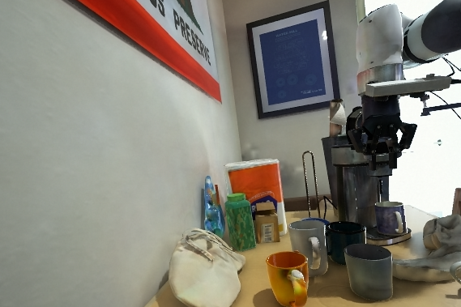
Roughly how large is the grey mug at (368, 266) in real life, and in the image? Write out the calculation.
Actual size ≈ 11.9 cm
Opposite edges: (368, 244), (368, 299)
Size in pixels = 299 − 244 = 55 px
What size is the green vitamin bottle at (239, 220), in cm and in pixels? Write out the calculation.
Actual size ≈ 17.0 cm
Opposite edges: (237, 201), (244, 250)
Size in pixels = √((244 − 237)² + (250 − 201)²) = 49 px
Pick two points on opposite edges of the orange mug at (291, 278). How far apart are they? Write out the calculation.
Actual size ≈ 8.0 cm
Opposite edges: (269, 280), (308, 278)
Size in pixels = √((308 − 269)² + (280 − 278)²) = 39 px
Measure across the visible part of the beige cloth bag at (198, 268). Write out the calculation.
Actual size ≈ 18.9 cm
Opposite edges: (173, 251), (237, 295)
Size in pixels = √((237 − 173)² + (295 − 251)²) = 78 px
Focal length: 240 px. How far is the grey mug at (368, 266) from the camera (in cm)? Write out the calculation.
Depth = focal length × actual size / size in pixels = 240 × 11.9 / 55 = 51.9 cm
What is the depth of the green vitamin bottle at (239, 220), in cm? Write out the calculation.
Depth = focal length × actual size / size in pixels = 240 × 17.0 / 49 = 83.3 cm
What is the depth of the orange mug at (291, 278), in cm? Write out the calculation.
Depth = focal length × actual size / size in pixels = 240 × 8.0 / 39 = 49.2 cm
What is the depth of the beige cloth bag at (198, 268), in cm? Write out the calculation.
Depth = focal length × actual size / size in pixels = 240 × 18.9 / 78 = 58.2 cm
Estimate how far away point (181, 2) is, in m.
1.020
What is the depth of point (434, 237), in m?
0.614
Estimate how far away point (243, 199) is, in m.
0.831
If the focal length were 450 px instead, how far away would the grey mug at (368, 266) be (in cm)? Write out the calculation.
Depth = focal length × actual size / size in pixels = 450 × 11.9 / 55 = 97.4 cm
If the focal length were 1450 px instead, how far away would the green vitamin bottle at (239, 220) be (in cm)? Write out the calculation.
Depth = focal length × actual size / size in pixels = 1450 × 17.0 / 49 = 503.1 cm
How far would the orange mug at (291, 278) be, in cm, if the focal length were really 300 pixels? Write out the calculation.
Depth = focal length × actual size / size in pixels = 300 × 8.0 / 39 = 61.5 cm
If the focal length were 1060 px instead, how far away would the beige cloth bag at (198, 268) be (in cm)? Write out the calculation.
Depth = focal length × actual size / size in pixels = 1060 × 18.9 / 78 = 256.8 cm
